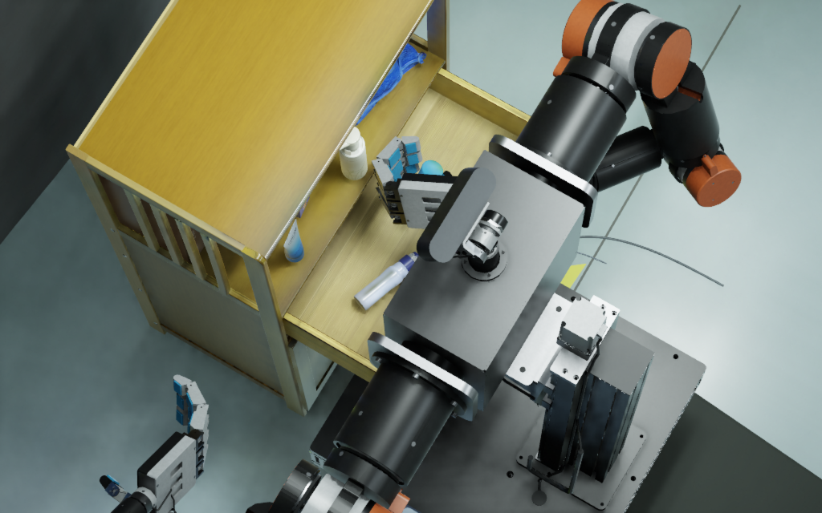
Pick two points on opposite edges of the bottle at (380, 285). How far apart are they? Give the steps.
Real size ≈ 10.8 cm
Edges: (358, 304), (405, 266)
Size in pixels = √((405 − 358)² + (304 − 266)²) = 60 px
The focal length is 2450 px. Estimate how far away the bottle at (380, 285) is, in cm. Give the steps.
Distance = focal length × real size ÷ size in pixels = 2450 × 10.8 ÷ 60 = 441.0 cm
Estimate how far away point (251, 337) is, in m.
4.52
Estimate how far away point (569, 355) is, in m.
3.82
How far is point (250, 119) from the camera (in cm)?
396.3
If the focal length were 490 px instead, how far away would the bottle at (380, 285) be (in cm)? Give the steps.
Distance = focal length × real size ÷ size in pixels = 490 × 10.8 ÷ 60 = 88.2 cm
